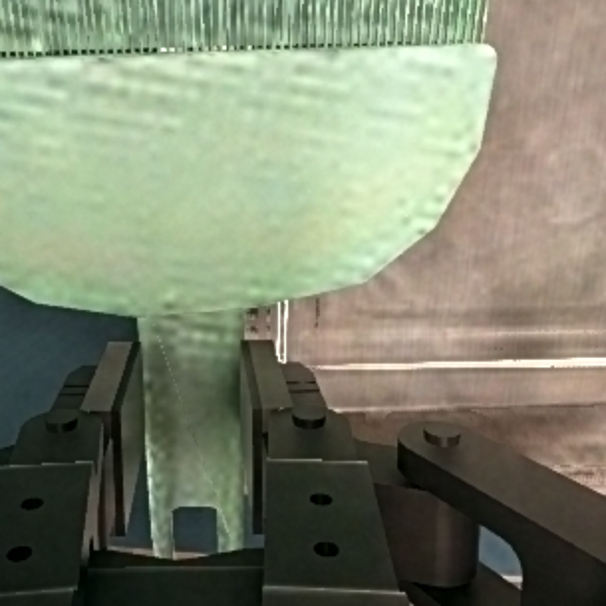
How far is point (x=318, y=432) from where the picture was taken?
Approx. 11 cm.
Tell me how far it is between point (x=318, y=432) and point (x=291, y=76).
Approx. 6 cm.
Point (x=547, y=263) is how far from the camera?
Approx. 22 cm.
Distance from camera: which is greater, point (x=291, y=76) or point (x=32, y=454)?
Point (x=291, y=76).
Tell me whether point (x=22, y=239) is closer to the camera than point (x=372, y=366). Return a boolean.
True
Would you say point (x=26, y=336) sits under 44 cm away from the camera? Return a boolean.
True
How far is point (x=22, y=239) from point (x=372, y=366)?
Approx. 12 cm.
